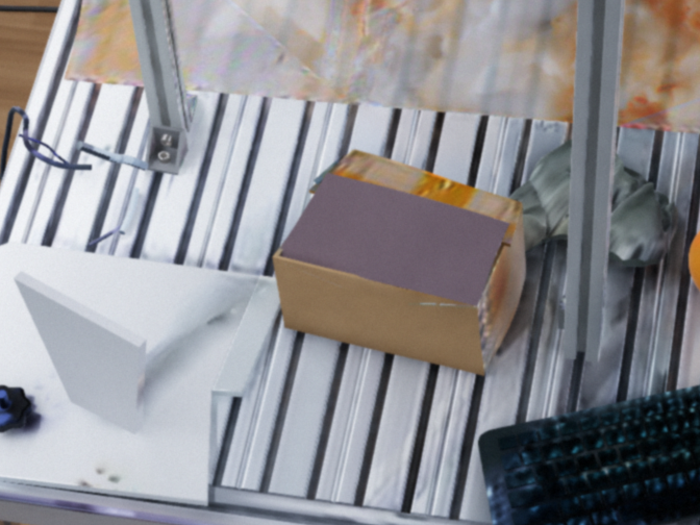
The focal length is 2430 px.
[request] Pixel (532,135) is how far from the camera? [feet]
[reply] 7.2 ft from the camera.
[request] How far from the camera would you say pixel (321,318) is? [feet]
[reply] Roughly 6.7 ft.
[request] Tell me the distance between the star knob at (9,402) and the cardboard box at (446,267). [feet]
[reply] Close to 1.3 ft.
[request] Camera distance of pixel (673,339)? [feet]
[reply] It's about 6.8 ft away.
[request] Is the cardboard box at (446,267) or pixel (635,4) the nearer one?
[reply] The cardboard box at (446,267) is closer to the camera.
